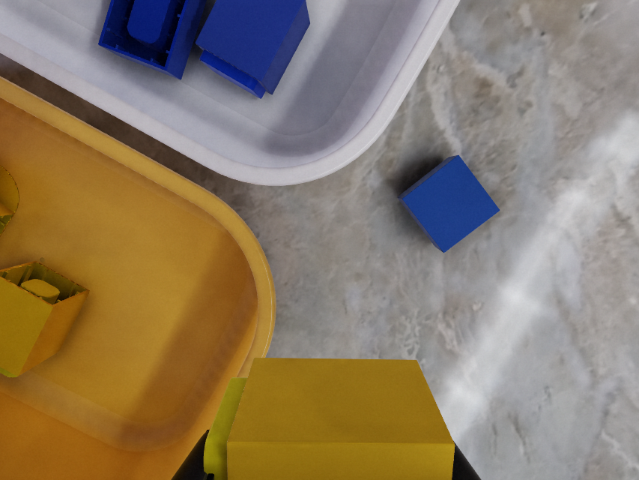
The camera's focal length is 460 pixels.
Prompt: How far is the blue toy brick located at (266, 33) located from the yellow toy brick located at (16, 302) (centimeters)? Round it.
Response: 16 cm.

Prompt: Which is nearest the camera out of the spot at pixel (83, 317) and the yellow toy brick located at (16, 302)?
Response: The yellow toy brick located at (16, 302).

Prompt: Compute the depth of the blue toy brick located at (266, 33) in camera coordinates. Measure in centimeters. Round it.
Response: 19 cm.

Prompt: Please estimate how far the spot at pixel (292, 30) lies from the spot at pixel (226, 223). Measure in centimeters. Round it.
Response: 9 cm.

